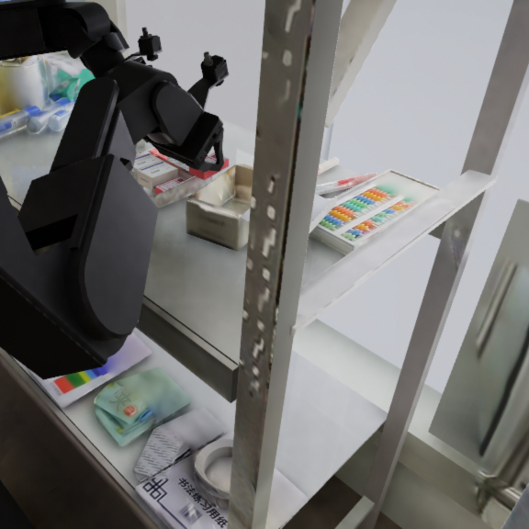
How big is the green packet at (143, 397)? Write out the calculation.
Physical span ≈ 17.4 cm
Edge pixels: (101, 425), (172, 379)
Span in pixels = √((172 − 101)² + (425 − 379)²) = 85 px
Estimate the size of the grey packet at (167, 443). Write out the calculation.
Physical span ≈ 18.2 cm
Edge pixels: (134, 464), (213, 416)
Span in pixels = √((213 − 134)² + (464 − 416)²) = 92 px
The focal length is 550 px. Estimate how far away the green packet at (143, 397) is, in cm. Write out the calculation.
Distance = focal length × physical span / span in pixels = 550 × 17.4 / 85 = 112.6 cm
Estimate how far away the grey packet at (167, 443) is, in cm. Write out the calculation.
Distance = focal length × physical span / span in pixels = 550 × 18.2 / 92 = 108.8 cm
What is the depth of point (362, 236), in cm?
75.8
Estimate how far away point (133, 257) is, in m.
0.472
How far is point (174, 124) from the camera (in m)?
0.650
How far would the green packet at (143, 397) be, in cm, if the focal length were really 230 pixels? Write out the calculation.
Distance = focal length × physical span / span in pixels = 230 × 17.4 / 85 = 47.1 cm
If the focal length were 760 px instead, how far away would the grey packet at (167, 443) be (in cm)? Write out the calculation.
Distance = focal length × physical span / span in pixels = 760 × 18.2 / 92 = 150.3 cm
